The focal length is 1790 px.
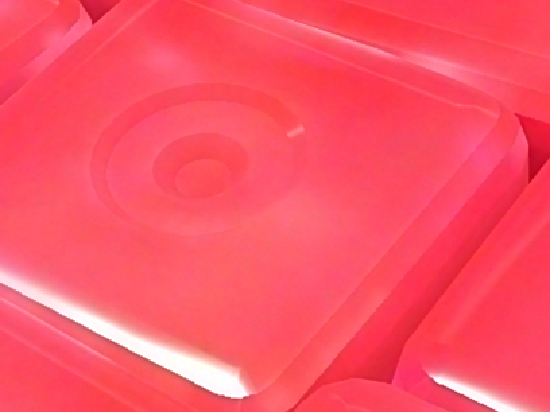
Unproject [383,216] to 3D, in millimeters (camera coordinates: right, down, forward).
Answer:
(11, 1, 189)

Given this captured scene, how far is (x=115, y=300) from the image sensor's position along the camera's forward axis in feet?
0.60

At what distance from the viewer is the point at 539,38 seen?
205mm

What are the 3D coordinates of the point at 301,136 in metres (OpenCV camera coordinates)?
(0.003, -0.008, 0.199)

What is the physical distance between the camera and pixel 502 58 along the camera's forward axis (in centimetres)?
20.3

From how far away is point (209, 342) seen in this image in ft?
0.59

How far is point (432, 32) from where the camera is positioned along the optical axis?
0.21m

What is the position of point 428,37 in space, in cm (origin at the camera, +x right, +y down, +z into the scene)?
(1.8, -2.0, 20.7)

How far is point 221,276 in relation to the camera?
18.5 cm

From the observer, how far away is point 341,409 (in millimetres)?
172

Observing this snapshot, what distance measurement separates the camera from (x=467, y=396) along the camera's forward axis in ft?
0.56

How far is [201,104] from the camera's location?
0.676 ft

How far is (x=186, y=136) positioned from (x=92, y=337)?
1.20 inches

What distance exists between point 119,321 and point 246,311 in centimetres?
1.3
